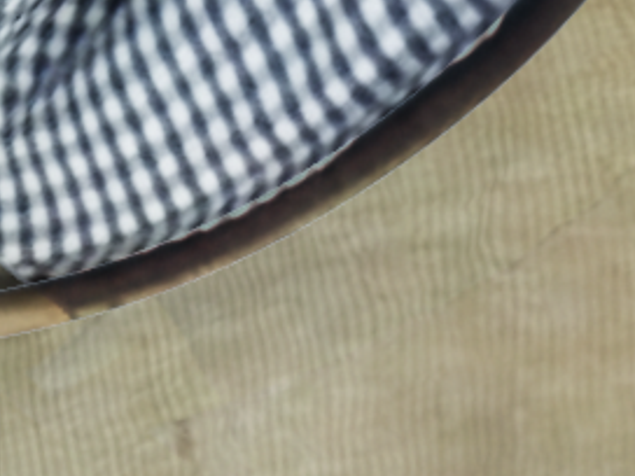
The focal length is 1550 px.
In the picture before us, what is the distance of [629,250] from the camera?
0.454 meters

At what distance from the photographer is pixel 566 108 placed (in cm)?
46.3

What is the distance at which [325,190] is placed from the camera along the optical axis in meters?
0.308

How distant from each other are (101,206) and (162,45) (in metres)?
0.038

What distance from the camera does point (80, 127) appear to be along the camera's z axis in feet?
1.063

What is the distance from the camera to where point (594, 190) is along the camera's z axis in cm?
45.7

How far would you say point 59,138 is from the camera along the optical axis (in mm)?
325

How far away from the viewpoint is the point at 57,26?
1.037 ft

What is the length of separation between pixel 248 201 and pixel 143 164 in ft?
0.080

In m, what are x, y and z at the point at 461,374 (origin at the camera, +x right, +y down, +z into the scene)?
(0.041, 0.039, 0.458)

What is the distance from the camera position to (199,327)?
1.514ft

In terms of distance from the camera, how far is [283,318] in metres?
0.460

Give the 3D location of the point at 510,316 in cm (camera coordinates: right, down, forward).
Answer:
(5.4, 2.2, 45.5)

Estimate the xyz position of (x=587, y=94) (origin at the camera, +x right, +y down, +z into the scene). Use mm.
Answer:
(77, -41, 464)
